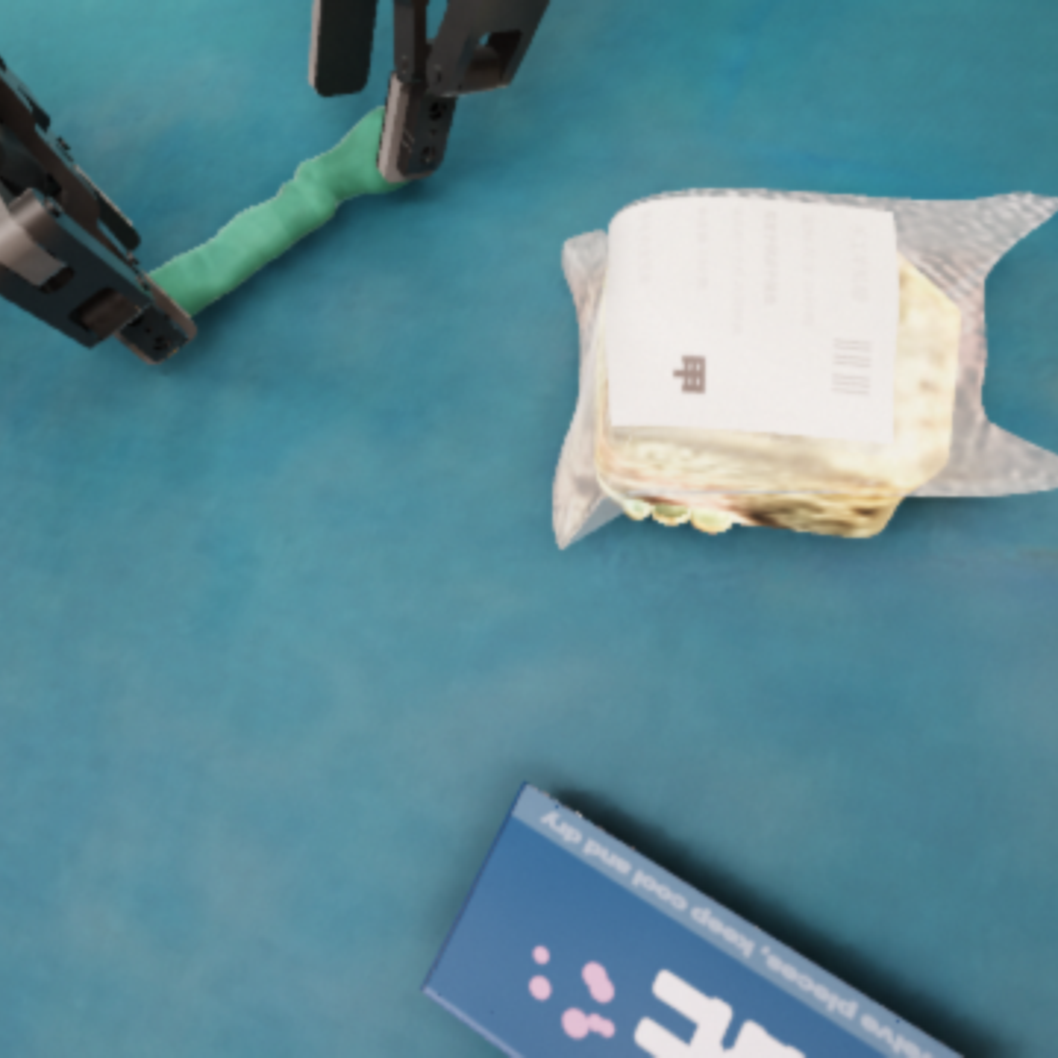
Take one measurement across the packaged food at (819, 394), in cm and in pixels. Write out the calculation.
Physical size ~ 9.1 cm
Endpoints: (812, 191), (825, 534)
Size in pixels = sqrt((825 - 812)**2 + (534 - 191)**2) = 343 px
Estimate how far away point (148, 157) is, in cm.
38.4
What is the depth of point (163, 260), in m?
0.360
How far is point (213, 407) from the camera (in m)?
0.328
